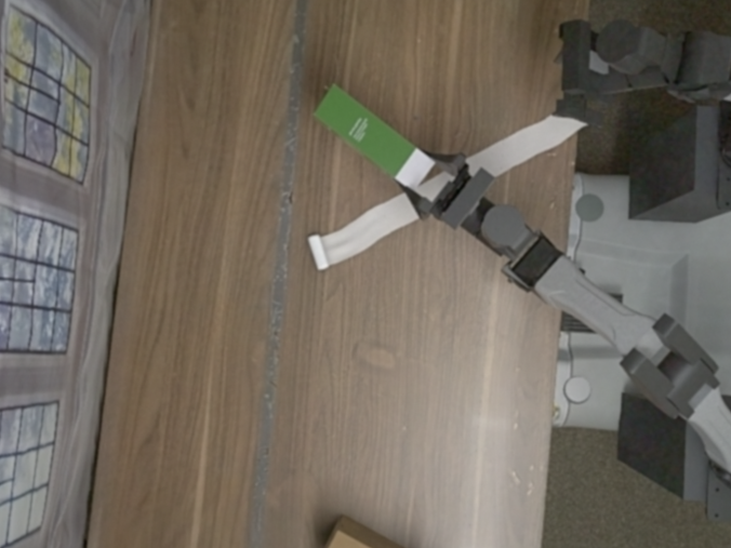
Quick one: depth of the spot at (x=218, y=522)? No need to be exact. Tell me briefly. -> Roughly 1.7 meters.
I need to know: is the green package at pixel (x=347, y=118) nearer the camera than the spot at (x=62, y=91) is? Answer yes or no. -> no
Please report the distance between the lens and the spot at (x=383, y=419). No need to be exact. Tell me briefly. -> Maybe 1.7 meters.
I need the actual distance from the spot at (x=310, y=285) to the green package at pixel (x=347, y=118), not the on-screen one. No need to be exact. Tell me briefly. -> Close to 0.3 meters.
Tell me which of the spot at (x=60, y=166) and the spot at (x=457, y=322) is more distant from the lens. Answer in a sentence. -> The spot at (x=457, y=322) is further away.
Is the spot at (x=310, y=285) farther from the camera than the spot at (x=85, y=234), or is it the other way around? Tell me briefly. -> The spot at (x=310, y=285).
